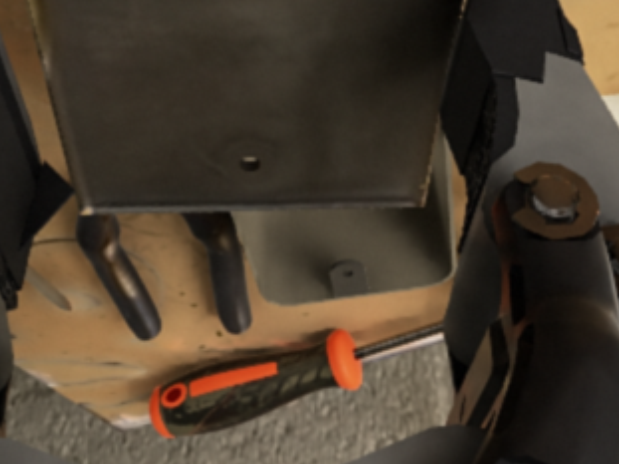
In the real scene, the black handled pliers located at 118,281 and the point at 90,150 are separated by 15.8 cm, point to point.
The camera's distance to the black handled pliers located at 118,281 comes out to 30.6 cm.
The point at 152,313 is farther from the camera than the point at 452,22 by 19.6 cm.
